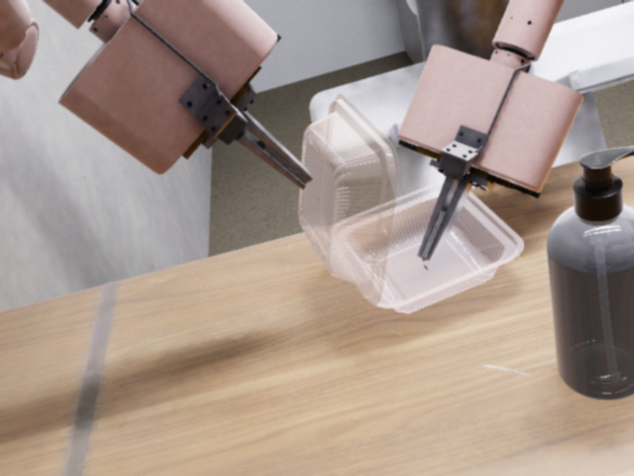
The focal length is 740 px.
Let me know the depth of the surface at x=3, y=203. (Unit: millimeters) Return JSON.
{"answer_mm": 1146}
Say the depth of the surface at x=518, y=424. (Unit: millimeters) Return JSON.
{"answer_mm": 557}
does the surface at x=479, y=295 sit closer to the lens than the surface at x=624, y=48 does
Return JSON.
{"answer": true}
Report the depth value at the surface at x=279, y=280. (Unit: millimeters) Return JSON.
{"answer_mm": 776}
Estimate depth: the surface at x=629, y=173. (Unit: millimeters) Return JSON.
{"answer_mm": 777}
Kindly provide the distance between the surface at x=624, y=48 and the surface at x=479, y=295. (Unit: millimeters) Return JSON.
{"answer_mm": 585}
